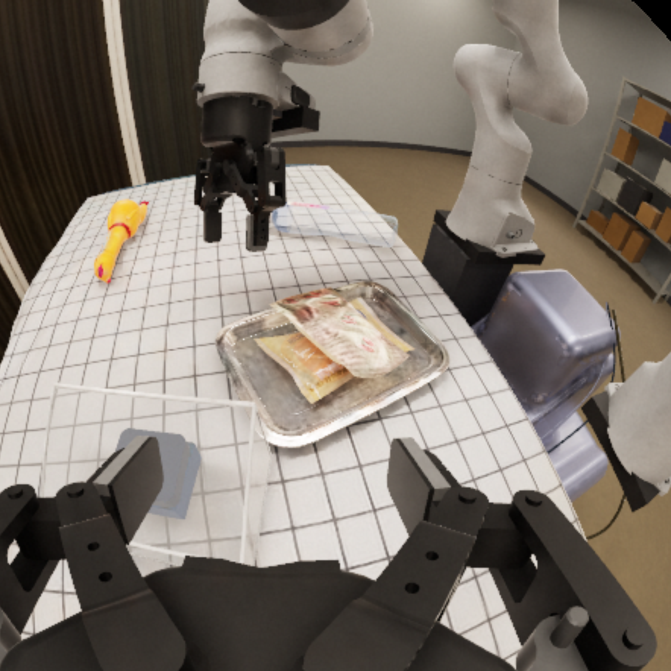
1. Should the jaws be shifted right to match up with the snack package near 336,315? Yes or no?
Yes.
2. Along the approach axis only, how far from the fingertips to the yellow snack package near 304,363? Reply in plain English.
0.249 m along the approach axis.
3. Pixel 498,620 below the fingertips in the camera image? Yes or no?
Yes.
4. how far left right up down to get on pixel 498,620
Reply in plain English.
0.198 m right and 0.214 m down in the gripper frame.
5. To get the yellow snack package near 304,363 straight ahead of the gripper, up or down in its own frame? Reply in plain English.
In the tool frame, the vertical direction toward the yellow snack package near 304,363 is down.
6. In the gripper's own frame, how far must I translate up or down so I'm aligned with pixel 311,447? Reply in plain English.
In the gripper's frame, the vertical correction needed to align with pixel 311,447 is 0.093 m down.
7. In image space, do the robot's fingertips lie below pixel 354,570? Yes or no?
No.
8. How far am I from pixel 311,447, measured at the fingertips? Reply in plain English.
Something like 0.218 m.
